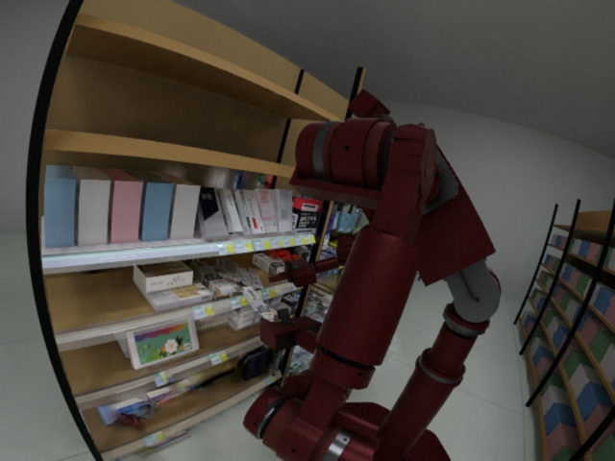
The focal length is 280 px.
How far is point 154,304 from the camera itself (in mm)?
688

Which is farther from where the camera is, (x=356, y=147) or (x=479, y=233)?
(x=479, y=233)

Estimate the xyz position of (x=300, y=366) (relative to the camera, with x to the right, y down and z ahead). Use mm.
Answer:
(-38, 712, 1336)

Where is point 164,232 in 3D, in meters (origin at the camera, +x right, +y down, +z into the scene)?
(-0.377, 0.006, 0.667)

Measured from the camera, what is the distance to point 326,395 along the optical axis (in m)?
0.24

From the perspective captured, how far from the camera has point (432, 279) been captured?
51.3 cm

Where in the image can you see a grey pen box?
(210, 210)

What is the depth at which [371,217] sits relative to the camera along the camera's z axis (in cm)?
116.4

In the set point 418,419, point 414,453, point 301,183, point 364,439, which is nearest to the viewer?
point 364,439

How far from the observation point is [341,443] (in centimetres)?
21.3

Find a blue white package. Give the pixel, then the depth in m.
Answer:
(137, 408), 0.766 m

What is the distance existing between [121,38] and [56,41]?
0.17 meters

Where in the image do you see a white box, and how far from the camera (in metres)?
[150,279], 0.720 metres

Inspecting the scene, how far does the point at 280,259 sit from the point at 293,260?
372mm

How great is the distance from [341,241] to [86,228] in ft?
2.61

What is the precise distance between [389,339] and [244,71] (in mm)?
707

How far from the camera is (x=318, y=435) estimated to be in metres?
0.22

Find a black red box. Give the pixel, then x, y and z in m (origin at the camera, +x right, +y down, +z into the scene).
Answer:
(300, 208), at (-0.027, -0.082, 1.054)

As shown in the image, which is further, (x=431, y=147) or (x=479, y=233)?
(x=479, y=233)

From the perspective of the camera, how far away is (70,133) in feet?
1.23

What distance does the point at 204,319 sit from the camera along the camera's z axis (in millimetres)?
976
